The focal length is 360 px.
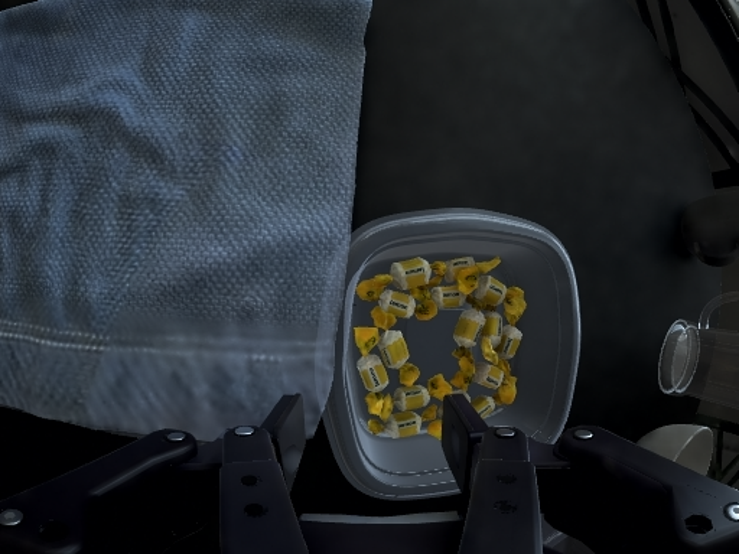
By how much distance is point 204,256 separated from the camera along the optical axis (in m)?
0.201

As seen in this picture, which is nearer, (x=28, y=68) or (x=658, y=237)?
(x=28, y=68)

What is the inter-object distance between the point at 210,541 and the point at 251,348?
167 mm

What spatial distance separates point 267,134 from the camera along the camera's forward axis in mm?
214

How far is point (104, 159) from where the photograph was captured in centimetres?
18.5

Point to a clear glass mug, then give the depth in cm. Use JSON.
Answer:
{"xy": [710, 357], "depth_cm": 26.6}

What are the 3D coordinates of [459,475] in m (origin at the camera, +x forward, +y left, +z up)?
(0.095, -0.027, -0.059)

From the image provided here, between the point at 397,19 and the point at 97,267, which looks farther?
the point at 397,19

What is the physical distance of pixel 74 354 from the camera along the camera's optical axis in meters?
0.182

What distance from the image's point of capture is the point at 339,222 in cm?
22.6

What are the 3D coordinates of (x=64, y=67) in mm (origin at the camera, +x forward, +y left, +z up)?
(171, 227, 156)

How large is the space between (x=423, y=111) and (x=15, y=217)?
0.307 meters

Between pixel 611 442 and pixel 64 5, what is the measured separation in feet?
1.364

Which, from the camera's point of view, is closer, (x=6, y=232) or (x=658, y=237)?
(x=6, y=232)

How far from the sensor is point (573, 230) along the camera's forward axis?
28.8cm

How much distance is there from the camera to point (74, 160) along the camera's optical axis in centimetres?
17.9

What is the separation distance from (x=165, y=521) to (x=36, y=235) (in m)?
0.217

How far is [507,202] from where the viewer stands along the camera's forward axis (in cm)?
26.8

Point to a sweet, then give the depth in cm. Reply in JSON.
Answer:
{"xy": [374, 372], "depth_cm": 22.6}
